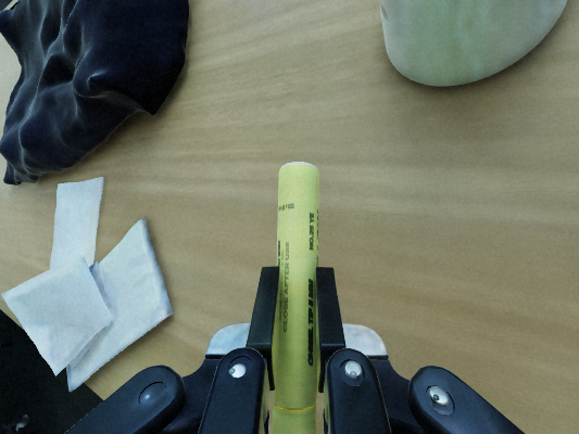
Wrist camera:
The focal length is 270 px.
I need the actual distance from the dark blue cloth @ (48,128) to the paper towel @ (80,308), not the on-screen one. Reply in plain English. 10.1 inches or so.
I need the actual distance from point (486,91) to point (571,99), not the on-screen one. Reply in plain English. 1.5 inches or so.
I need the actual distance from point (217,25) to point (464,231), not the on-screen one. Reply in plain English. 12.3 inches or so.
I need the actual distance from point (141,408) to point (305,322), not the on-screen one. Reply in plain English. 2.1 inches or so.
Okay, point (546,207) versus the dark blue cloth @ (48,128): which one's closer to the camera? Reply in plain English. Point (546,207) is nearer the lens.
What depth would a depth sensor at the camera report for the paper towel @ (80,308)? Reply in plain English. Maybe 12.6 inches.
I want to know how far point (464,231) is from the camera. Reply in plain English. That's 6.0 inches.
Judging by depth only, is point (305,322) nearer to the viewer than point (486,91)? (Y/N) Y
